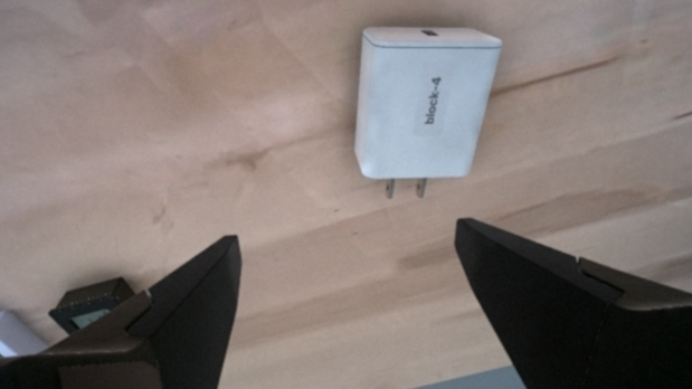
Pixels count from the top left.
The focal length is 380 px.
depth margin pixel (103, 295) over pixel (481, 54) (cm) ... 4.8
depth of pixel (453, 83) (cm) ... 12.2
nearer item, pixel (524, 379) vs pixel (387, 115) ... pixel (524, 379)
